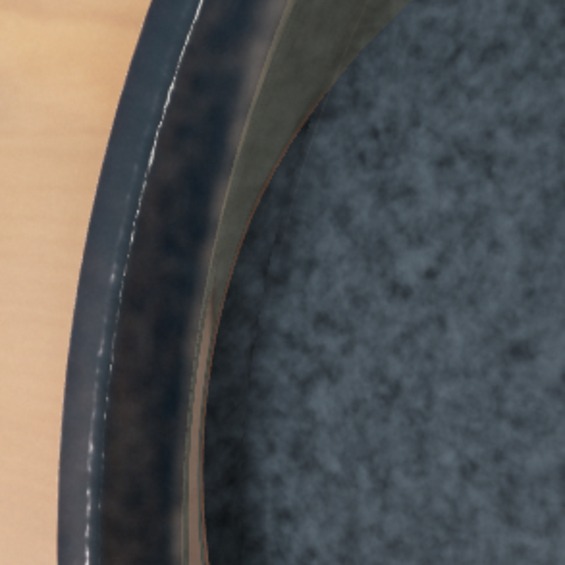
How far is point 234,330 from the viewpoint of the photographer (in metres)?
0.188

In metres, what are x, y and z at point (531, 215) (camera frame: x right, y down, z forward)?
(0.034, -0.009, 0.167)

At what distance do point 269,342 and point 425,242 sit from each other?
31 mm

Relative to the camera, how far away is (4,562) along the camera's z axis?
0.229m

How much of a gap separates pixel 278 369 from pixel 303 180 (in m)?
0.030

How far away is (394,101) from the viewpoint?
17.9 cm

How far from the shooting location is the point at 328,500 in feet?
0.606

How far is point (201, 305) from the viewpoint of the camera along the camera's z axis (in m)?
0.184

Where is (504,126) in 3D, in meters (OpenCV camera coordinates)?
(0.031, -0.022, 0.169)

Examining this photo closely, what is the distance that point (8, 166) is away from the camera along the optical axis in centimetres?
23.0

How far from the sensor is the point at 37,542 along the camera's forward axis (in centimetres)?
22.4

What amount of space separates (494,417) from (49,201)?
9.7cm

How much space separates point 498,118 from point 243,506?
7.2 cm

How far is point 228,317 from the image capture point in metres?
0.187

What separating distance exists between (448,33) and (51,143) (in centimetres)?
8.3

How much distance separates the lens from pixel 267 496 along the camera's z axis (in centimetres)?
19.1

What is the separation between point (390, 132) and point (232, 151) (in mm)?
24

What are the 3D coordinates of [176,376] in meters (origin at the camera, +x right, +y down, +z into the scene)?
(-0.016, 0.014, 0.184)
